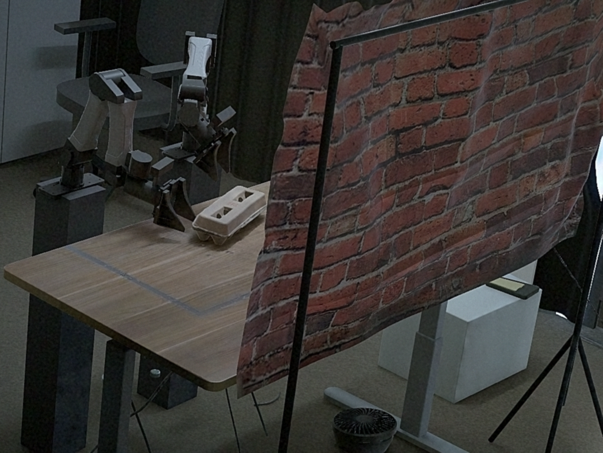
Give me the range from the camera to the egg carton near [235, 204]. [meters]
4.43 metres.
Give me the range from the camera to the floor fan near [367, 431]. [meters]
5.07 metres.
Give me the range from the camera to pixel [15, 410]. [meters]
5.10 metres.
Give me the range from the camera to pixel [331, 273]. [meters]
3.81 metres.
Give me the range from the camera to pixel [374, 332]. [meters]
4.10 metres.
Give me the range from the camera to pixel [374, 100]. [meters]
3.74 metres.
depth of pixel [84, 174]
[meters]
4.66 metres.
